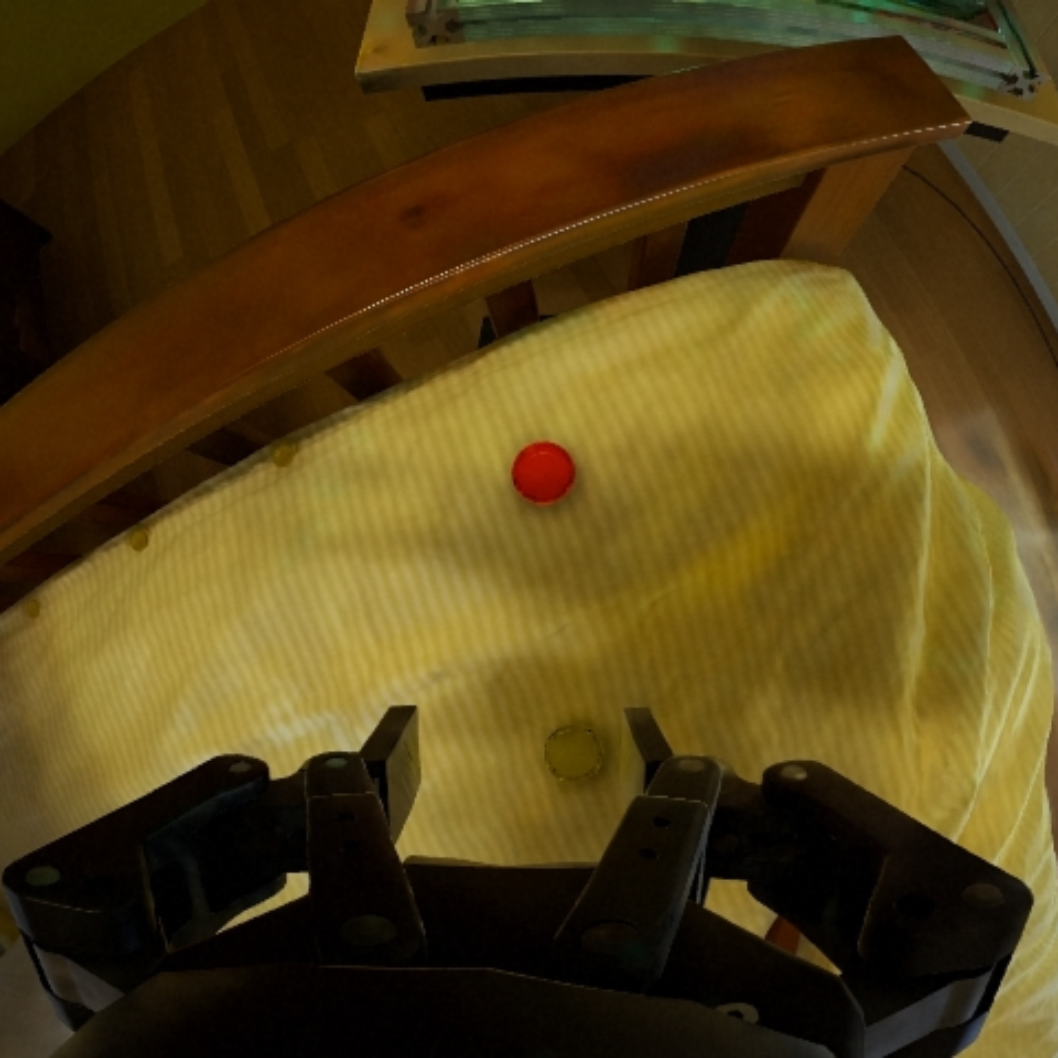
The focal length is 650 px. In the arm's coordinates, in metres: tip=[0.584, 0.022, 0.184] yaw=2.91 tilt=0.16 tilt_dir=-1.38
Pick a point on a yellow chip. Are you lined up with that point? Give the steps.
Yellow chip: pixel (585, 757)
Going straight down, the gripper lands at: (551, 665)
Offset right in the image ≈ 0.018 m
Offset up in the image ≈ -0.051 m
Image right, in the arm's axes = (cos(yaw), sin(yaw)) = (cos(2.91), sin(2.91)) = (-0.973, 0.230)
Image up, in the arm's axes = (-sin(yaw), cos(yaw)) = (-0.230, -0.973)
Move = offset right × image right + offset up × image up = 0.018 × (-0.973, 0.230) + (-0.051) × (-0.230, -0.973) = (-0.006, 0.054) m
Target = tip + move = (0.584, 0.022) + (-0.006, 0.054) = (0.578, 0.076) m
Distance to move = √((-0.006)² + 0.054²) = 0.054 m
Lined up (within 0.02 m)? 0.054 ≥ 0.02, so no
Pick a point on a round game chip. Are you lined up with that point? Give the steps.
Round game chip: pixel (538, 470)
Going straight down, the gripper lands at: (551, 665)
Offset right in the image ≈ -0.005 m
Offset up in the image ≈ 0.100 m
Image right, in the arm's axes = (cos(yaw), sin(yaw)) = (cos(2.91), sin(2.91)) = (-0.973, 0.230)
Image up, in the arm's axes = (-sin(yaw), cos(yaw)) = (-0.230, -0.973)
Move = offset right × image right + offset up × image up = -0.005 × (-0.973, 0.230) + 0.100 × (-0.230, -0.973) = (-0.018, -0.098) m
Target = tip + move = (0.584, 0.022) + (-0.018, -0.098) = (0.566, -0.076) m
Distance to move = √((-0.018)² + (-0.098)²) = 0.100 m
Lined up (within 0.02 m)? 0.100 ≥ 0.02, so no
